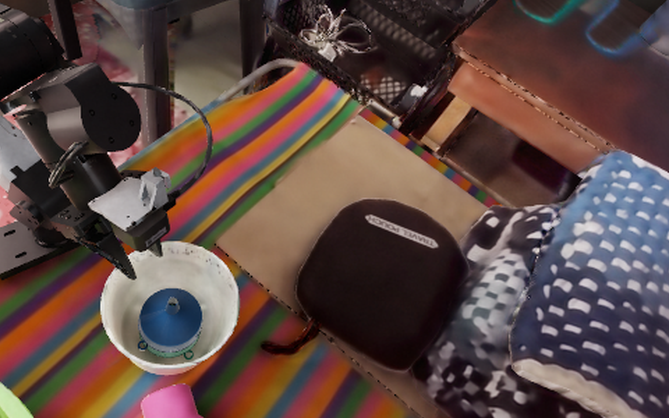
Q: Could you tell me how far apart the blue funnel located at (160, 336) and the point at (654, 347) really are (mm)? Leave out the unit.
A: 571
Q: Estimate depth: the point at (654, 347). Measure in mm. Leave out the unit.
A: 533
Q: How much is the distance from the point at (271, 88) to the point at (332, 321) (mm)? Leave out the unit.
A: 531
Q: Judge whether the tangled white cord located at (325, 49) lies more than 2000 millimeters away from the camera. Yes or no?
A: No.
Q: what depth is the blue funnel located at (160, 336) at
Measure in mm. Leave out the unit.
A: 539
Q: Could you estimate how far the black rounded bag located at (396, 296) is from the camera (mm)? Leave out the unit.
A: 672
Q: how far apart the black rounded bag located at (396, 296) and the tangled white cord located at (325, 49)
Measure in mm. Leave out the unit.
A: 651
